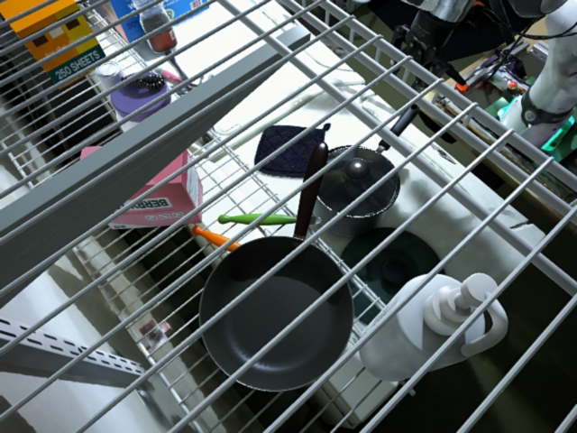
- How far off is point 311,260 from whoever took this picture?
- 577mm
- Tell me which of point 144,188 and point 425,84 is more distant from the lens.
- point 425,84
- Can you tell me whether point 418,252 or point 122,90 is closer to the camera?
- point 122,90
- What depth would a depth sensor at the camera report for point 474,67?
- 1354mm
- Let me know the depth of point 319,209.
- 890mm
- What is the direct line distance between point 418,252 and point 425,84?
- 363mm
